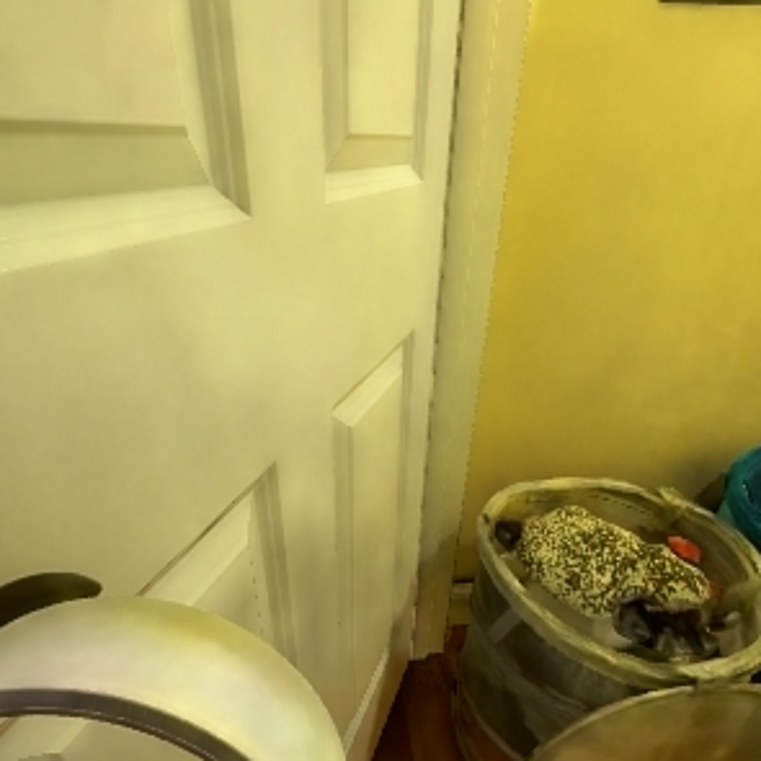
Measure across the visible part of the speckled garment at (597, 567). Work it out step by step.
Physical size ≈ 16.6 cm
Endpoints: (578, 611), (617, 526)
Size in pixels = √((617 - 578)² + (611 - 526)²) = 94 px
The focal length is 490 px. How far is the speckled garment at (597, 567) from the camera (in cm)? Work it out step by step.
Distance from the camera = focal length × physical size / size in pixels = 490 × 16.6 / 94 = 86.5 cm
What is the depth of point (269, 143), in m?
0.297
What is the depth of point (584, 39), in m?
0.680
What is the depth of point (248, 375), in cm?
32.6
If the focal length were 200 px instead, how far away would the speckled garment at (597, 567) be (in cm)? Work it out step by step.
Distance from the camera = focal length × physical size / size in pixels = 200 × 16.6 / 94 = 35.3 cm
